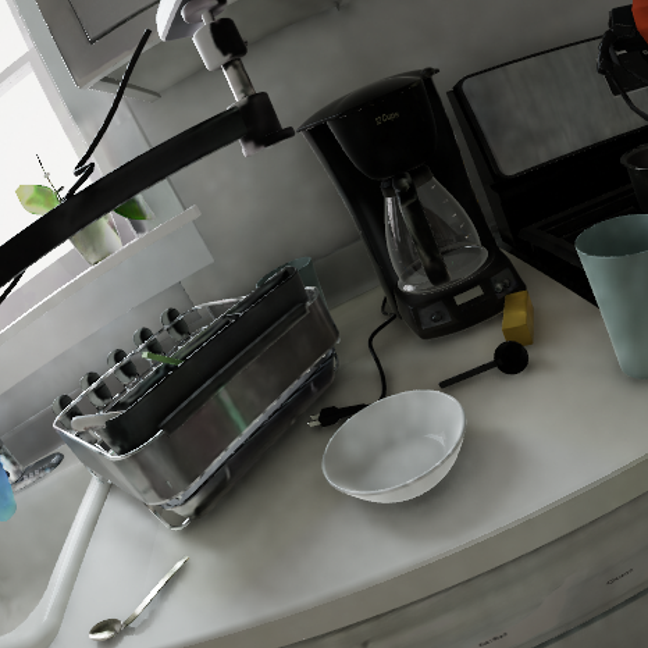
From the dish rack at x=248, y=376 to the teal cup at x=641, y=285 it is thirty-eight centimetres.
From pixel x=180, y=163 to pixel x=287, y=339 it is twenty-nine centimetres.
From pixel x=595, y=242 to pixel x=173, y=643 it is fifty-one centimetres.
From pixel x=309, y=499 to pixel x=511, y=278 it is thirty-seven centimetres.
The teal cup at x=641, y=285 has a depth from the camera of thirty-four centimetres.
